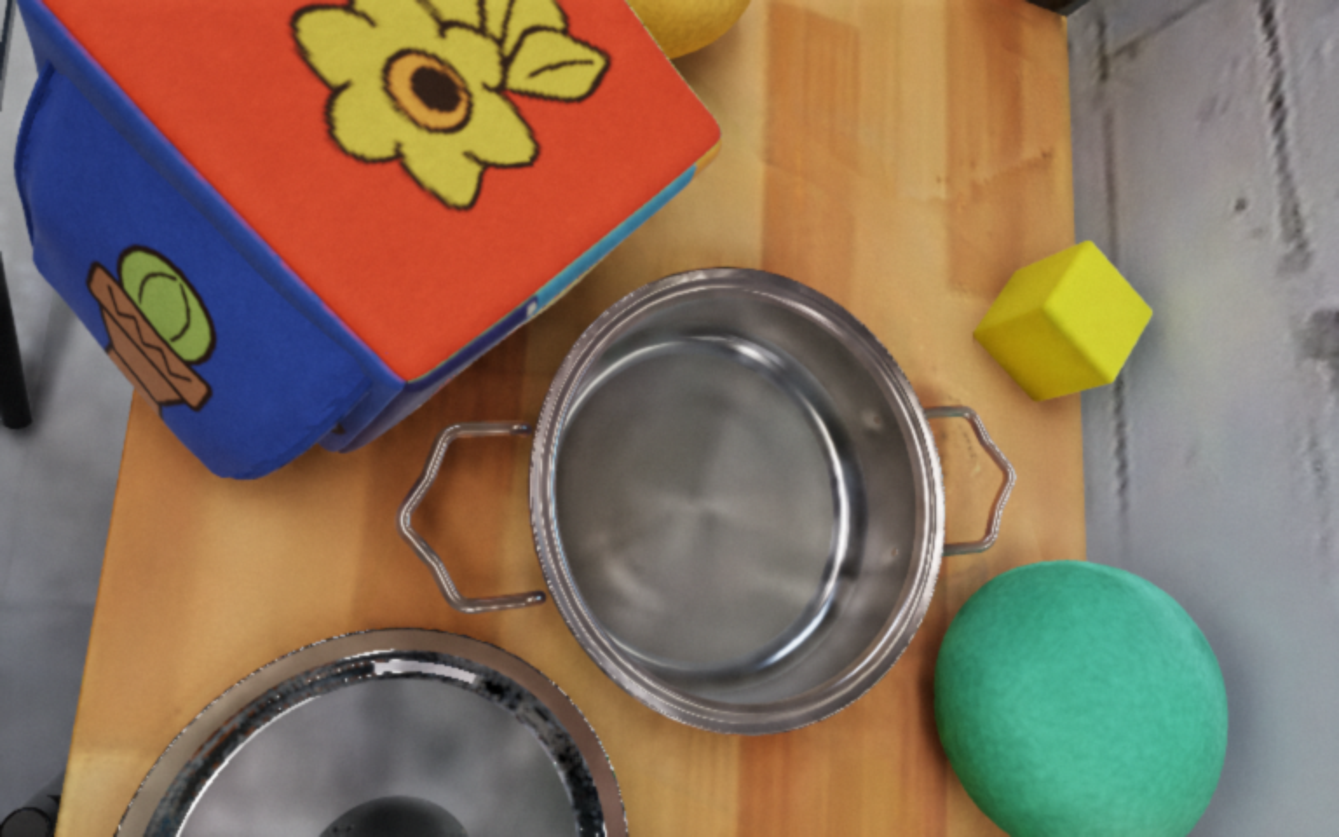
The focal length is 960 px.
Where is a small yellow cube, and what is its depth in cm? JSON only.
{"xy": [1076, 290], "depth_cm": 25.7}
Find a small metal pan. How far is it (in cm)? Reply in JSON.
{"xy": [729, 494], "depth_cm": 23.6}
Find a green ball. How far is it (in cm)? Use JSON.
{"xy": [1062, 731], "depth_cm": 20.8}
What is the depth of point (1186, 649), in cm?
21.5
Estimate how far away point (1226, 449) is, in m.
0.245
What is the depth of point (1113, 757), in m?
0.205
